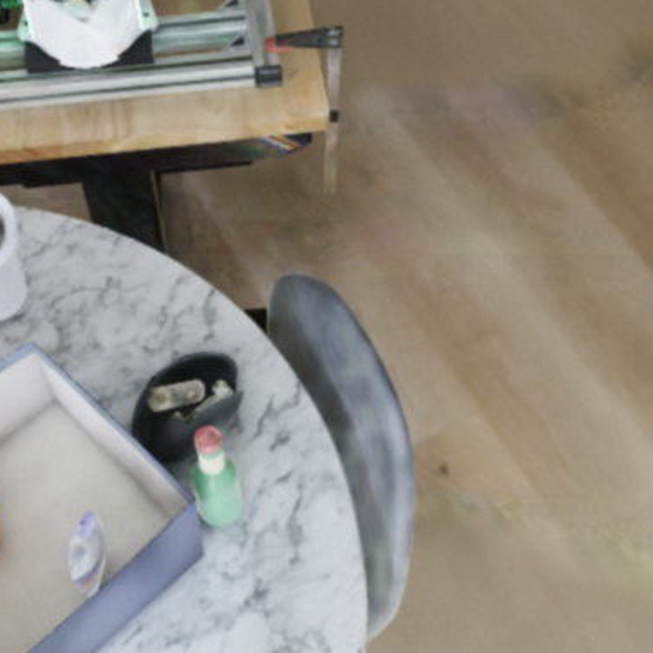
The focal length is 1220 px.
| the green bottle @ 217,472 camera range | 1.23 m |
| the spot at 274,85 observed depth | 1.69 m |
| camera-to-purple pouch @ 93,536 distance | 1.20 m |
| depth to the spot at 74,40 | 1.61 m |
